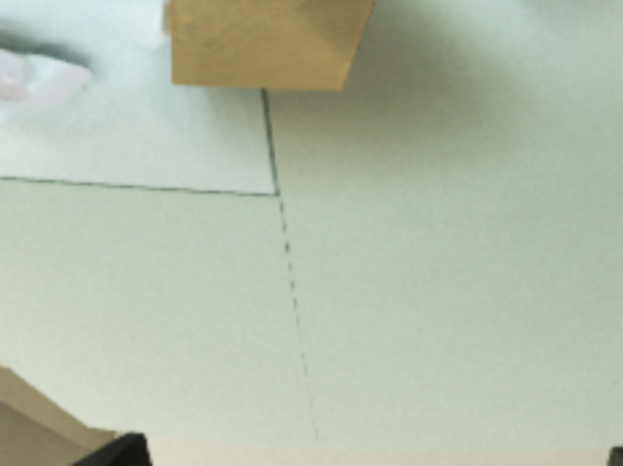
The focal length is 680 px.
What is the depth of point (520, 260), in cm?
32.5
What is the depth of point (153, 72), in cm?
21.8
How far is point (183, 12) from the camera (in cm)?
19.4
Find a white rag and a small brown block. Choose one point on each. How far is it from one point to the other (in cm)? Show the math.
White rag: at (39, 74), depth ≈ 20.4 cm
Small brown block: at (303, 47), depth ≈ 20.7 cm
Gap in the image plane ≈ 9.0 cm
Depth gap = 20.7 - 20.4 = 0.3 cm
Straight-line distance = √(gap in the image plane² + depth gap²) = √(9.0² + 0.3²) = 9.0 cm
